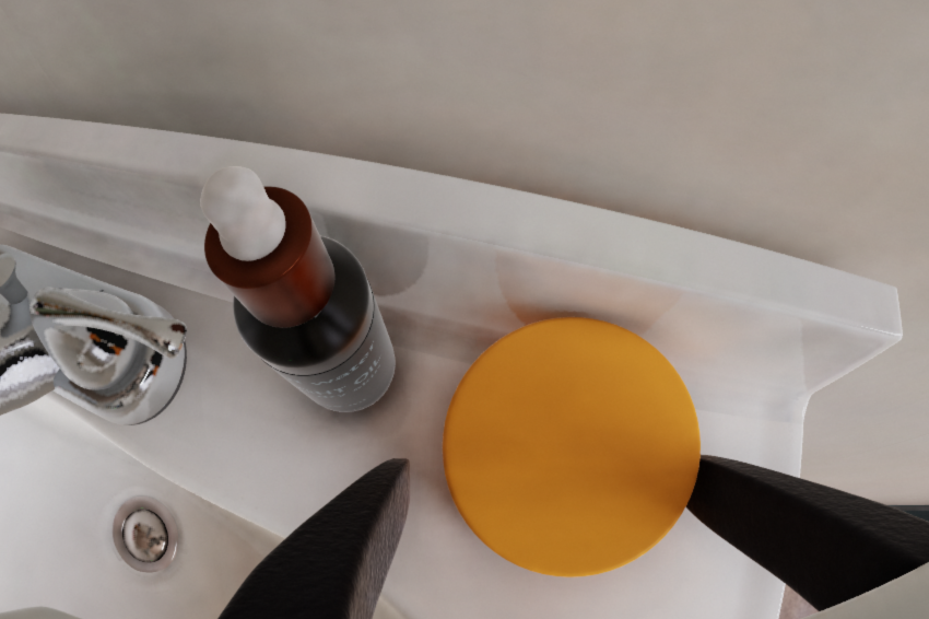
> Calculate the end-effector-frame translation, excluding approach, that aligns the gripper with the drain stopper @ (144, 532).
Left: 22.2 cm, then down: 10.7 cm
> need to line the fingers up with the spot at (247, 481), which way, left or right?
Left
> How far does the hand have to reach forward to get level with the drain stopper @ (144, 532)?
12.3 cm
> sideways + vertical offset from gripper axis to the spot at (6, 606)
Left: 33.9 cm, then down: 17.7 cm
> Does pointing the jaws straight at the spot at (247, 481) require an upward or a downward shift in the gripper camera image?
Down
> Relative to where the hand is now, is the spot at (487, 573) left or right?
Left
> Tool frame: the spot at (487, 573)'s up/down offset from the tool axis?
Down: 3.9 cm
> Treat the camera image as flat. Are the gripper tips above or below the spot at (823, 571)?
Above
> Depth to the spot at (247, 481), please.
16.3 cm
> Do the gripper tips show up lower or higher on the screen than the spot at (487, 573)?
Higher
